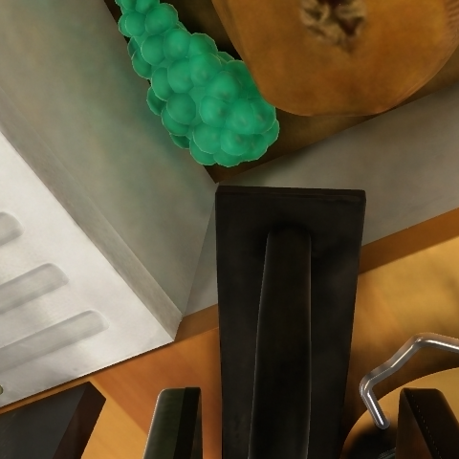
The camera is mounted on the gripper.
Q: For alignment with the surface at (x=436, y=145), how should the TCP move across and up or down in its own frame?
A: Correction is 0.047m to the right and 0.037m up.
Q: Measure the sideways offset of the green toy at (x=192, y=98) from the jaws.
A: Best guess: 0.029m to the left.
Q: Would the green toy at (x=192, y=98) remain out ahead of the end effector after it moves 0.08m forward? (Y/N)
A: Y.
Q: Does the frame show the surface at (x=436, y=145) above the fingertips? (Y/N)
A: Y.
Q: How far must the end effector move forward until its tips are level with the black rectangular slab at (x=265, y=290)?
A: Estimated 0.018m.
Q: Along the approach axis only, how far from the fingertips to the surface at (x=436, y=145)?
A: 0.089m ahead.
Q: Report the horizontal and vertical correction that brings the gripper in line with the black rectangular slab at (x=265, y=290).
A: About 0.006m to the left and 0.019m up.
